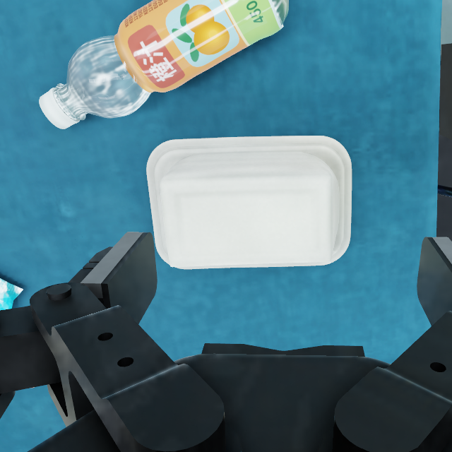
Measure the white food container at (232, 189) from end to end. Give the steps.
Real size ≈ 18.7 cm
Edge pixels: (150, 204), (351, 199)
Size in pixels = √((351 - 150)² + (204 - 199)²) = 201 px
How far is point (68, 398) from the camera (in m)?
0.09
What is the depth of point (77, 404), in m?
0.09
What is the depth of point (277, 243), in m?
0.40
